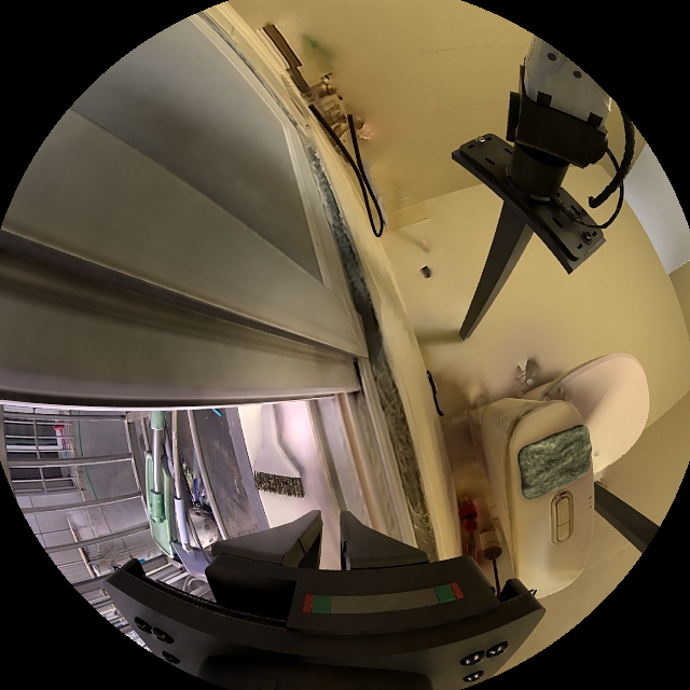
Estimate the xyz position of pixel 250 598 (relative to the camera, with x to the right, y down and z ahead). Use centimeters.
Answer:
(-2.4, 6.5, 3.7)

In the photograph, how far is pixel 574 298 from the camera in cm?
90.8

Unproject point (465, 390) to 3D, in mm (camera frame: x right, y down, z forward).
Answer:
(570, 217, 1083)

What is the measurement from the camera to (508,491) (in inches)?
11.05

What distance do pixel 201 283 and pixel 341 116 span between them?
1071mm

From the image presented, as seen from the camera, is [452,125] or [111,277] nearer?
[111,277]

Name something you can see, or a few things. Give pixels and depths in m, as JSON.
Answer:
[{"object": "green flat mop", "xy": [163, 502], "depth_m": 0.346}, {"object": "green cloth", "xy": [568, 454], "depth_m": 0.231}, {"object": "red valves", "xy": [468, 518], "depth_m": 0.818}, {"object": "brush", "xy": [272, 456], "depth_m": 0.276}, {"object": "toilet tank", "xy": [526, 540], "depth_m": 0.239}, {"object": "light purple squeegee", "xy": [196, 563], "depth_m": 0.316}]

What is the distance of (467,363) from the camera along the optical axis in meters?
1.097

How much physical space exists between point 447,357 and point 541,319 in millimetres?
543

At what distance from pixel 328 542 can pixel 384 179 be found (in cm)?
139.6

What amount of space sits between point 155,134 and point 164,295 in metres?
0.072

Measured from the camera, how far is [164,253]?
57mm

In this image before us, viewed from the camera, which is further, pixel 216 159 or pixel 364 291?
pixel 364 291

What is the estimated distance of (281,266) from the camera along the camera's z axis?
0.125 meters

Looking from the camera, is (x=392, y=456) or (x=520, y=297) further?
(x=520, y=297)

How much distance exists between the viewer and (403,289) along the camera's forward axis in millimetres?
1263

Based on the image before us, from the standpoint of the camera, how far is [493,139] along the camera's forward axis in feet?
0.684

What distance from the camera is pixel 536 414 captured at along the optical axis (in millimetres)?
283
